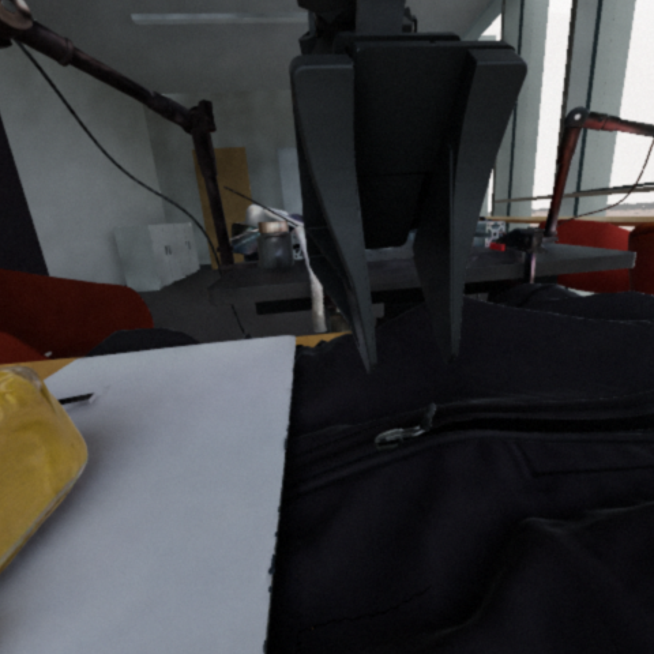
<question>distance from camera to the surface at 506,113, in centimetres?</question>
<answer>10.8 cm</answer>
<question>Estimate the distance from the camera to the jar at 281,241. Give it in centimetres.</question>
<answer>49.3 cm</answer>
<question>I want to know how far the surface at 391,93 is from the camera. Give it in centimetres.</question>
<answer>11.3 cm</answer>
